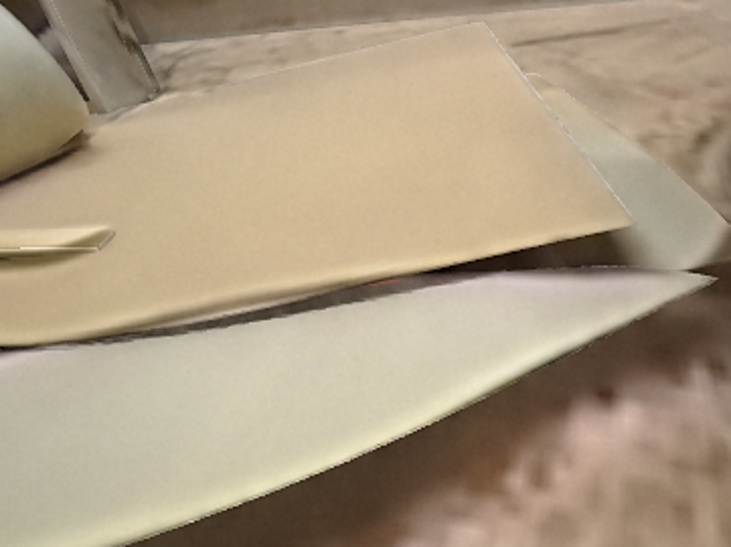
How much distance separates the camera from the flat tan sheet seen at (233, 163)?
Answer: The flat tan sheet seen at (233, 163) sits about 38.1 cm away.
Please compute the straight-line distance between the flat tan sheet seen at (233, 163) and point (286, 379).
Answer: About 21.9 cm apart.
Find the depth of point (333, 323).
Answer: Its depth is about 23.3 cm.
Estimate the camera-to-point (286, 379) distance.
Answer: Looks like 20.5 cm.
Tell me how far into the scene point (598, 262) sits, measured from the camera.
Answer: Maybe 23.7 cm.
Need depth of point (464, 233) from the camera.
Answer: The camera is 24.6 cm from point (464, 233).
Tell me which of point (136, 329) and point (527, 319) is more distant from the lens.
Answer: My answer is point (136, 329).
